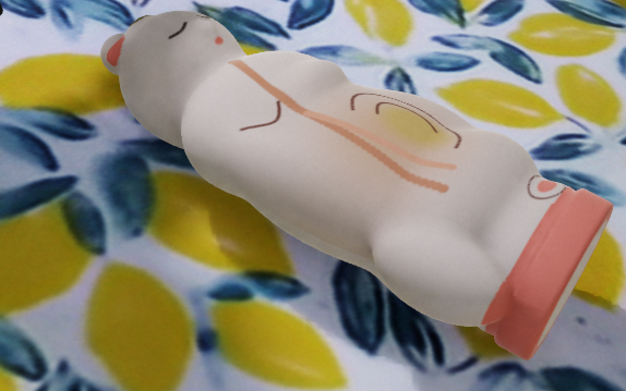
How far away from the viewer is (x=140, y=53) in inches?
19.39

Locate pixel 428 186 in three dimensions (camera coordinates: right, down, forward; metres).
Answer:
(0.040, -0.003, 0.437)

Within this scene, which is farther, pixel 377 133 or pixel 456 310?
pixel 377 133

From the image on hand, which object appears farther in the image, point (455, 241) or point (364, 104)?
point (364, 104)

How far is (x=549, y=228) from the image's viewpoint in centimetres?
43.3

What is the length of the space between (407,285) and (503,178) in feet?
0.19

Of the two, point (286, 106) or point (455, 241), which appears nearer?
point (455, 241)

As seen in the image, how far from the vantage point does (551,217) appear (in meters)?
0.44

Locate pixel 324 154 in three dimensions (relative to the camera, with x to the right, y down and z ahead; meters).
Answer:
(0.004, -0.015, 0.441)

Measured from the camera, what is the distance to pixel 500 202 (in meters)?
0.44

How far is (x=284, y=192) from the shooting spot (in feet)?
1.45

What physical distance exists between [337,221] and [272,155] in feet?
0.11

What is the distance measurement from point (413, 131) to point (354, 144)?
2.5 cm

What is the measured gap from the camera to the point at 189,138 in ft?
1.53

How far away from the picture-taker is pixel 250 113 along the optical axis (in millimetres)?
457

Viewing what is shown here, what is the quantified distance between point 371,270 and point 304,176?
4.3cm

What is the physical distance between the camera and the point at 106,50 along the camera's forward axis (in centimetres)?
52.3
